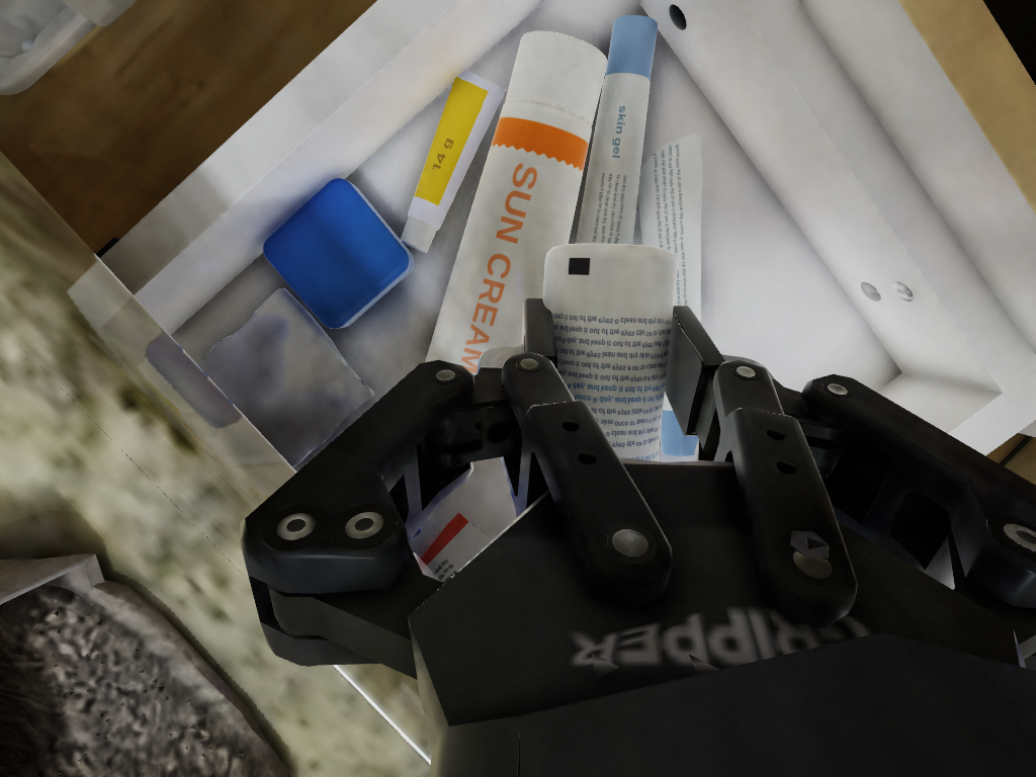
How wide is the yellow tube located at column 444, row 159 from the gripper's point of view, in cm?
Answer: 1.7 centimeters
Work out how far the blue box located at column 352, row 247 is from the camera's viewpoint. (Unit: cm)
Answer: 21.9 centimeters
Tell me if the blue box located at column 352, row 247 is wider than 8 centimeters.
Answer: no
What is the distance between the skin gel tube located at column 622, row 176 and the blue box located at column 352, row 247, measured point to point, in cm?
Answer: 10.9 centimeters
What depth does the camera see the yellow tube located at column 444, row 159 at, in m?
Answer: 0.221 meters
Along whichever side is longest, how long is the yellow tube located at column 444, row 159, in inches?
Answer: 2.4 inches
